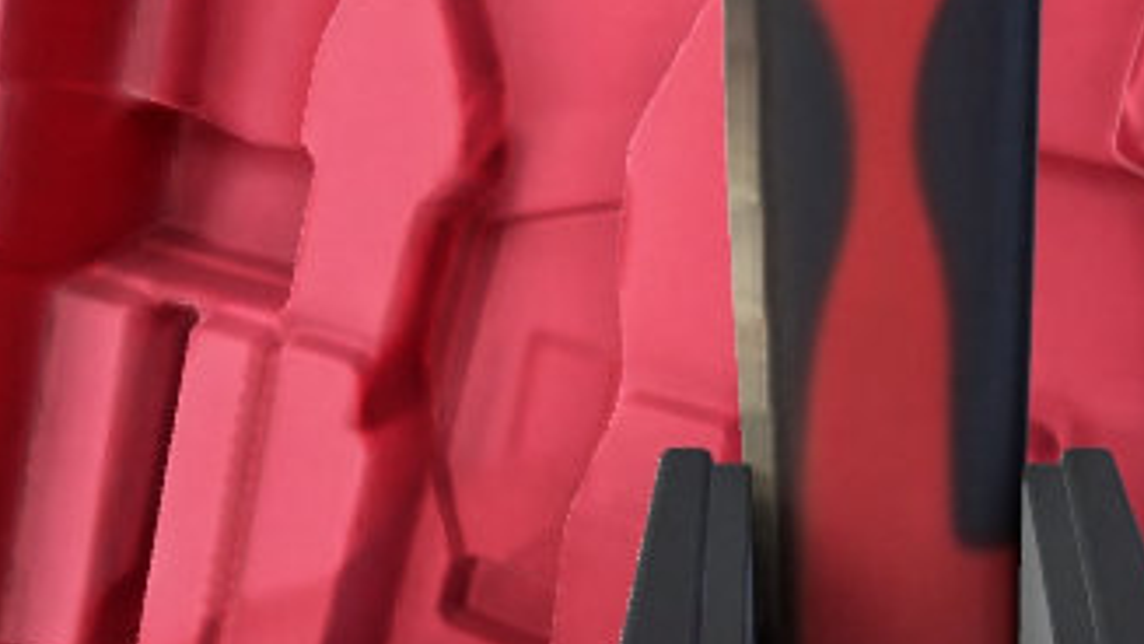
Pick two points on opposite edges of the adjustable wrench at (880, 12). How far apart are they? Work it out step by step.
True size ≈ 2.5 cm
Opposite edges: (724, 12), (1041, 12)
Size in the image = 1041 - 724 = 317 px
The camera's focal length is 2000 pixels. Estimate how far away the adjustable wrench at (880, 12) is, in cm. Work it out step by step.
Distance from the camera = focal length * true size / size in the image = 2000 * 2.5 / 317 = 15.8 cm
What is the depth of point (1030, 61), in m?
0.155
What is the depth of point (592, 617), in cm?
24.2
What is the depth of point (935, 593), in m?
0.157
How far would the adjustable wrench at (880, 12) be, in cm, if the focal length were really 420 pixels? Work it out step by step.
Distance from the camera = focal length * true size / size in the image = 420 * 2.5 / 317 = 3.3 cm
